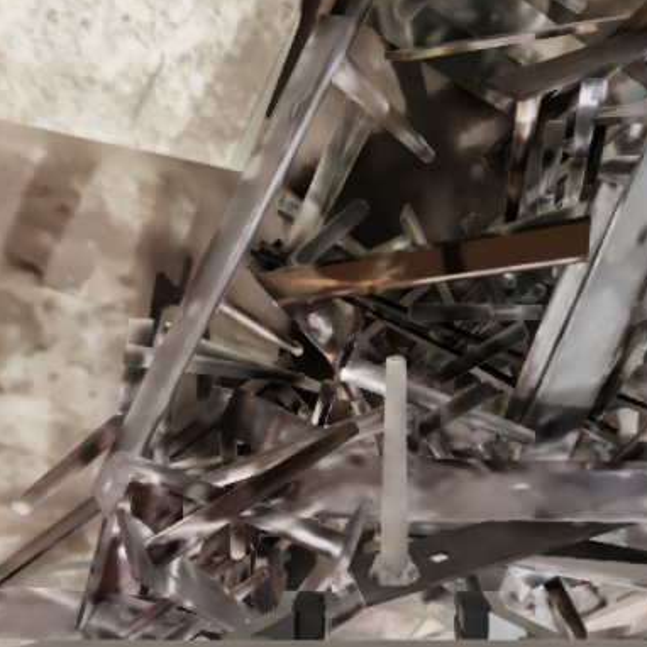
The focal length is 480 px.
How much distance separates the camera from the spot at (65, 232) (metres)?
0.435 metres

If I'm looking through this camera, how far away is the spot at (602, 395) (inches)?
15.1 inches

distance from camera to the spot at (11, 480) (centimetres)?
47.9 centimetres

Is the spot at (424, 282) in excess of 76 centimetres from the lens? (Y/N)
N

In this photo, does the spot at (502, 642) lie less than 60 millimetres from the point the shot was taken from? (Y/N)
N

